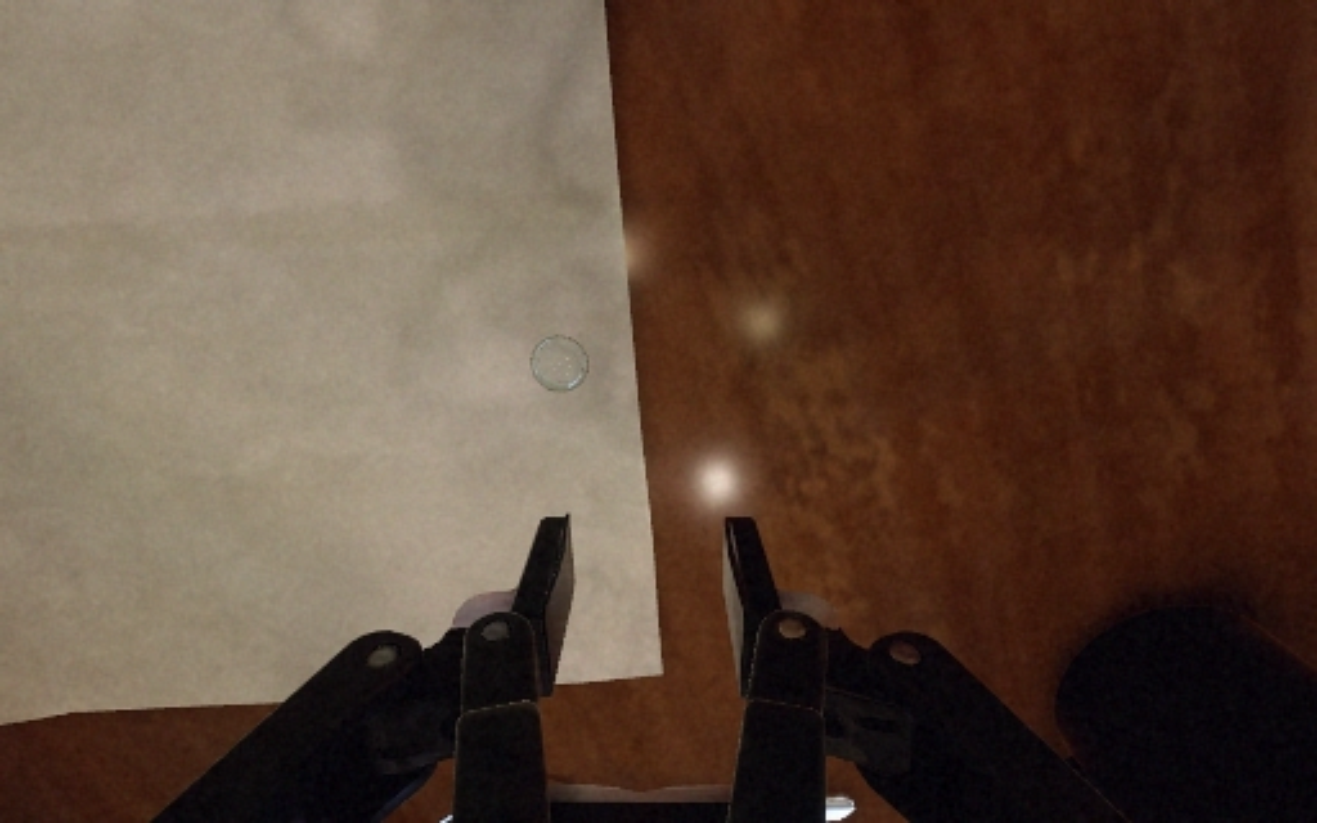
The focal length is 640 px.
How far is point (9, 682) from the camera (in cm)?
24.0
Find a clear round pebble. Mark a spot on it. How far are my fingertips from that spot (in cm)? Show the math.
Where the fingertips would meet: at (647, 547), depth ≈ 16.2 cm
Clear round pebble: at (564, 358), depth ≈ 19.0 cm
Forward = object depth − fingertip depth = 19.0 − 16.2 = 2.8 cm
Right of the fingertips ≈ -2.5 cm
Down from the fingertips ≈ -5.0 cm
Distance = √(forward² + right² + down²) = √(2.8² + (-2.5)² + (-5.0)²) = 6.3 cm
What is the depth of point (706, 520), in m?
0.220
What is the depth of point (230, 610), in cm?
23.0
